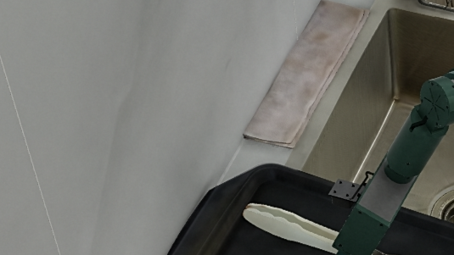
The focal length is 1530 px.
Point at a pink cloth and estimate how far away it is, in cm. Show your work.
Position in the image: (334, 32)
Edge pixels: (284, 61), (328, 86)
Size in the image = √((328 − 284)² + (86 − 61)²) = 51 px
Real size ≈ 7.2 cm
Depth = focal length × real size ÷ size in the image = 1530 × 7.2 ÷ 51 = 216.0 cm
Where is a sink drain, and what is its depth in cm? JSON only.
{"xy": [441, 212], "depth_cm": 212.9}
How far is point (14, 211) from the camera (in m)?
1.465
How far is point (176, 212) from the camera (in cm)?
185.1
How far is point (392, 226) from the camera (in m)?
1.874
